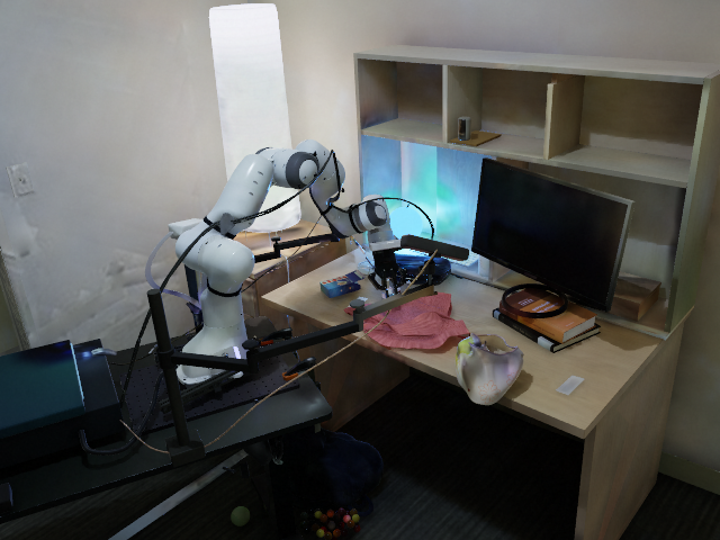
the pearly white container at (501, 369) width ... 0.18 m.
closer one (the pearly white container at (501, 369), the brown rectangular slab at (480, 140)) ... The pearly white container.
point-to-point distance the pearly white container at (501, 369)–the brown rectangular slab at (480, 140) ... 0.88 m.
